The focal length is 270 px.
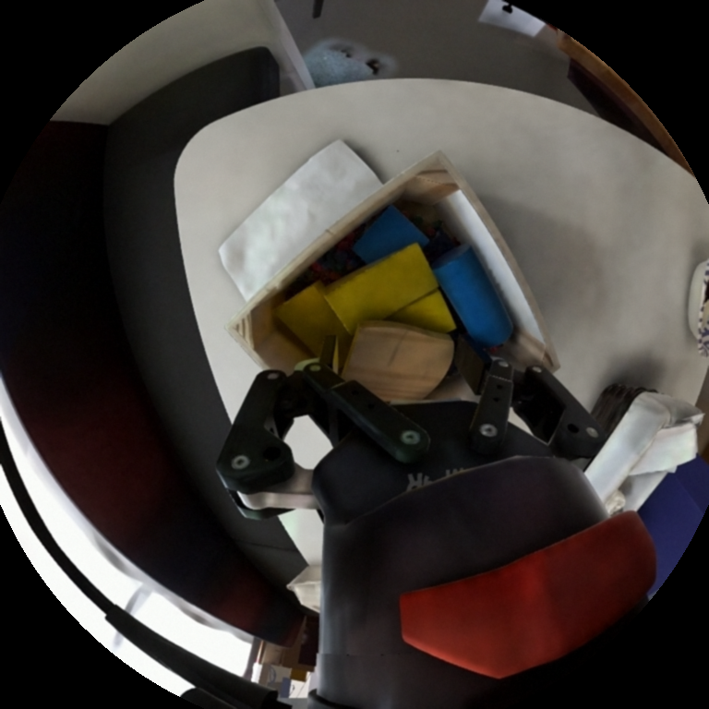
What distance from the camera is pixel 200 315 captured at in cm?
19.1

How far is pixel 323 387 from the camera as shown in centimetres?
10.2

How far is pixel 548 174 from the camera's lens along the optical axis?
0.419 feet

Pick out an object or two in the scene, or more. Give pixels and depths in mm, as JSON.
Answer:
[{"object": "yellow block", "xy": [344, 296], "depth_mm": 145}, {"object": "blue cylinder block", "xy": [470, 270], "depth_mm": 128}]

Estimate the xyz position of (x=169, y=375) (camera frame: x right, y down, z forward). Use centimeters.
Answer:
(-45.0, 5.0, 53.5)

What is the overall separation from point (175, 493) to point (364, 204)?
0.89 meters

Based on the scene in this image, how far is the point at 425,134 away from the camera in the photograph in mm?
130

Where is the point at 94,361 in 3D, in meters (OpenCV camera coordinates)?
(-0.603, 0.016, 0.404)

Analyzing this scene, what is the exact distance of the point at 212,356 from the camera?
0.20 meters

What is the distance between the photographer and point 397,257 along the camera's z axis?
0.445 feet

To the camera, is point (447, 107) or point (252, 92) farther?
point (252, 92)

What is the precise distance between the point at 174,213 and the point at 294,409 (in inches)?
20.58

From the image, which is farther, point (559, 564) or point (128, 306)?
point (128, 306)

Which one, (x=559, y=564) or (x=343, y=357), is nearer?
(x=559, y=564)

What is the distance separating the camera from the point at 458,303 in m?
0.14

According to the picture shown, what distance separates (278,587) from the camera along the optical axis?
3.464 ft

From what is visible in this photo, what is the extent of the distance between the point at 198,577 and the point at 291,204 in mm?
1091

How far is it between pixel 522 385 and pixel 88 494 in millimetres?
789
